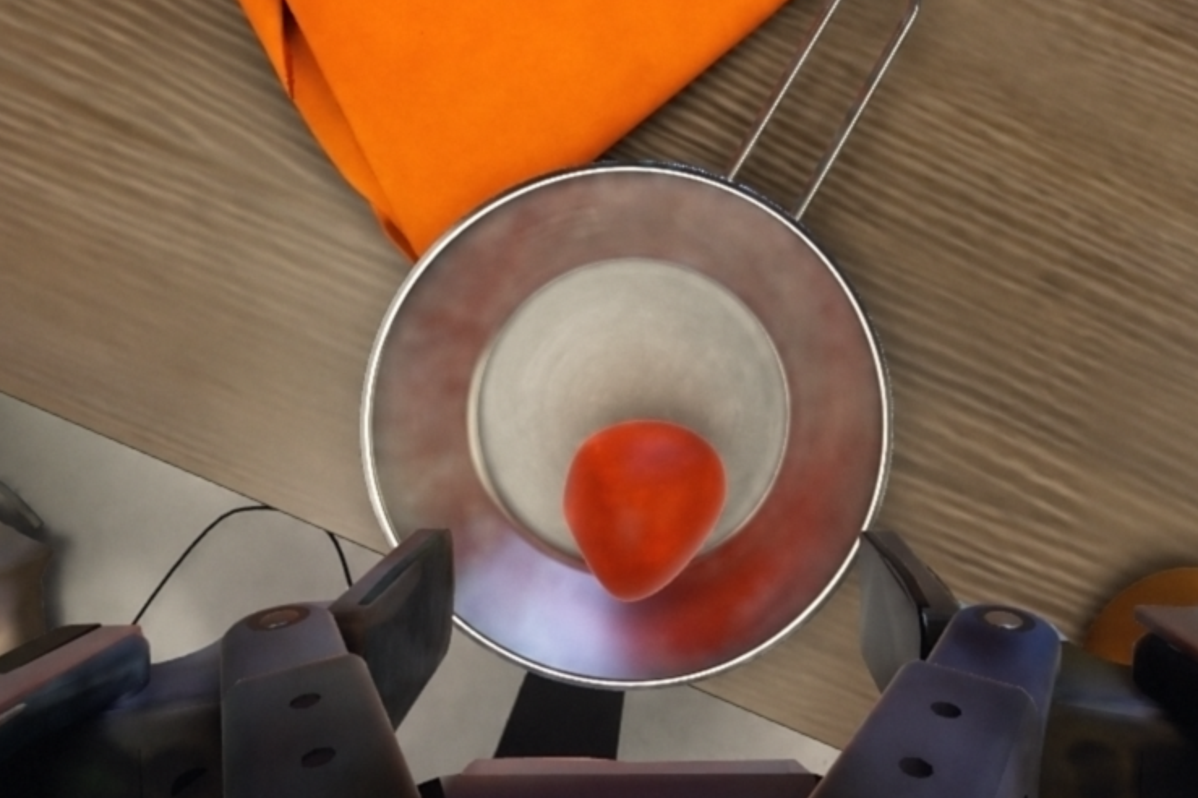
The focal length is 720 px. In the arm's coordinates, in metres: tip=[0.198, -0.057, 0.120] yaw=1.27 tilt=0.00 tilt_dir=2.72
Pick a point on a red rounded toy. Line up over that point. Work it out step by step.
Red rounded toy: pixel (613, 508)
Going straight down, the gripper lands at: (661, 521)
Offset right in the picture ~ -0.012 m
Offset up in the picture ~ 0.004 m
Picture right, in the arm's axes = (cos(yaw), sin(yaw)) = (cos(1.27), sin(1.27)) = (0.296, 0.955)
Picture up, in the arm's axes = (-sin(yaw), cos(yaw)) = (-0.955, 0.296)
Move = offset right * picture right + offset up * picture up = -0.012 * (0.296, 0.955) + 0.004 * (-0.955, 0.296) = (-0.007, -0.010) m
New position = tip + move = (0.198, -0.057) + (-0.007, -0.010) = (0.191, -0.067) m
Length of the move = sqrt((-0.007)**2 + (-0.010)**2) = 0.012 m
Lined up before moving (within 0.02 m)? 0.012 < 0.02, so yes
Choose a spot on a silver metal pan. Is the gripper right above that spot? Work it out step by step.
Silver metal pan: pixel (517, 326)
Going straight down, the gripper lands at: (661, 521)
Offset right in the picture ~ -0.043 m
Offset up in the picture ~ 0.044 m
Picture right, in the arm's axes = (cos(yaw), sin(yaw)) = (cos(1.27), sin(1.27)) = (0.296, 0.955)
Picture up, in the arm's axes = (-sin(yaw), cos(yaw)) = (-0.955, 0.296)
Move = offset right * picture right + offset up * picture up = -0.043 * (0.296, 0.955) + 0.044 * (-0.955, 0.296) = (-0.055, -0.028) m
New position = tip + move = (0.198, -0.057) + (-0.055, -0.028) = (0.143, -0.085) m
Length of the move = sqrt((-0.055)**2 + (-0.028)**2) = 0.062 m
Lined up (within 0.02 m)? 0.062 >= 0.02, so no
